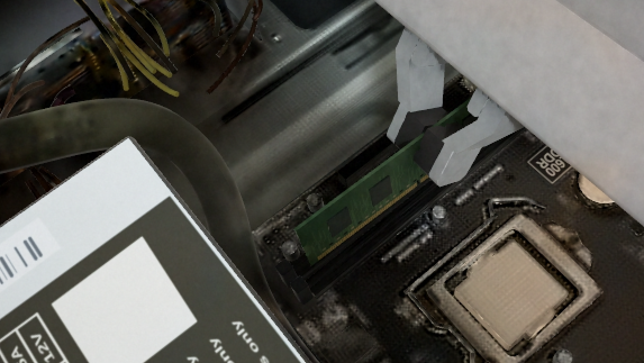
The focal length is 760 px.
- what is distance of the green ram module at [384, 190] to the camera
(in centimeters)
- 28.7 centimetres.
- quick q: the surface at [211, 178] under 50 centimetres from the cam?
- Yes.
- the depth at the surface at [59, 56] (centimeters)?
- 34.2 centimetres.
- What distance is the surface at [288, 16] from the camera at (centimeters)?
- 41.0 centimetres.
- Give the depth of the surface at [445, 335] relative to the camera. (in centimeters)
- 29.7 centimetres.
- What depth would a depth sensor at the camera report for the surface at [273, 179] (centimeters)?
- 34.9 centimetres.
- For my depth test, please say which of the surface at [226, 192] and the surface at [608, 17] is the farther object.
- The surface at [226, 192].
